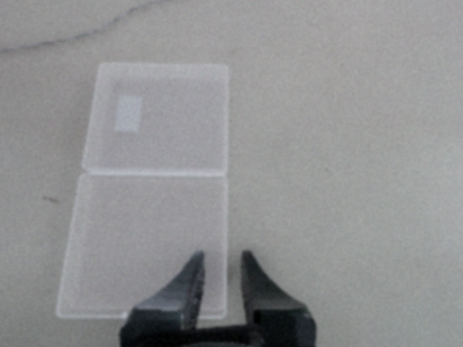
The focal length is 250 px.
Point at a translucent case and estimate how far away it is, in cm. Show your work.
Location: (160, 128)
Opposite edges: (76, 190), (228, 192)
Apparent size = sqrt((228 - 76)**2 + (192 - 190)**2) = 152 px
Physical size ~ 11.1 cm
Depth = focal length * physical size / apparent size = 250 * 11.1 / 152 = 18.3 cm
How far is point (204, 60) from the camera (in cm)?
22.4
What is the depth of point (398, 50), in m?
0.229
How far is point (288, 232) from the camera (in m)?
0.184
